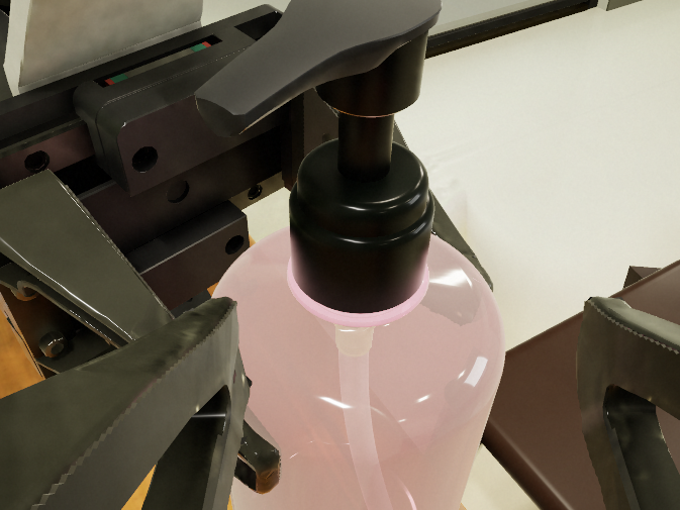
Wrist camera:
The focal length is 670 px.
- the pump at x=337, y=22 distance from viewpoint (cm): 8.9
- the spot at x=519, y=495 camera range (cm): 113.5
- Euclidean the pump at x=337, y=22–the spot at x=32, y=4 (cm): 7.7
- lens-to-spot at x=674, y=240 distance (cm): 161.2
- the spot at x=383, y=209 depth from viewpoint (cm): 10.9
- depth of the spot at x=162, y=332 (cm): 7.8
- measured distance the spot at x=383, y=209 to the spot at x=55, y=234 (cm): 6.7
